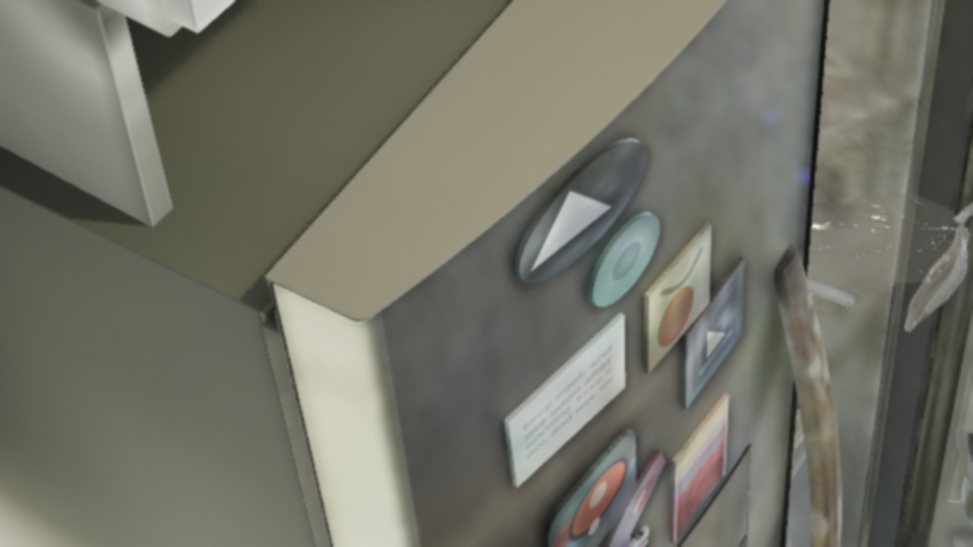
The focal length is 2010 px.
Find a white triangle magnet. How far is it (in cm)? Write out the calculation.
Location: (584, 208)
Edges: (521, 278), (640, 143)
Size in the image = √((640 - 521)² + (278 - 143)²) = 180 px
Actual size ≈ 9.4 cm
Depth = focal length × actual size / size in the image = 2010 × 9.4 / 180 = 105.0 cm
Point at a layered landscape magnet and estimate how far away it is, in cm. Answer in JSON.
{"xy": [687, 468], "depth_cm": 128.9}
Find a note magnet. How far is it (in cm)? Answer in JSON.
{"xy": [592, 379], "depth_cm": 109.8}
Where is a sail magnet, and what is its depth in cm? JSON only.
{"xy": [700, 365], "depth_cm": 122.3}
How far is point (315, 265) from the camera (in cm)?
92.8
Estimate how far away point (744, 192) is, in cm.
117.4
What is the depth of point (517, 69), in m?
1.003
